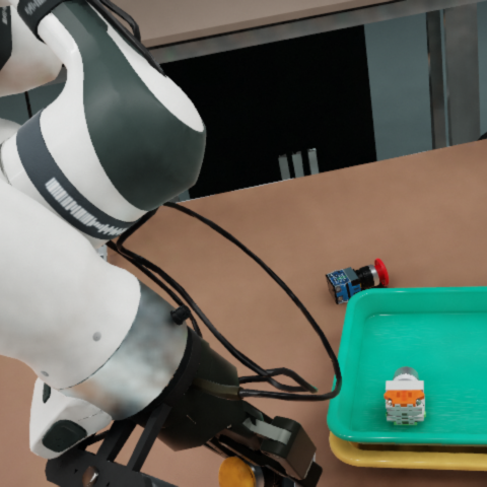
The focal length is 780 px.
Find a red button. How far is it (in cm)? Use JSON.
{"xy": [345, 284], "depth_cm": 101.8}
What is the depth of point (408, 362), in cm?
85.9
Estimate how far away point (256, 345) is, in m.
0.98
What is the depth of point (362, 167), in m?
1.38
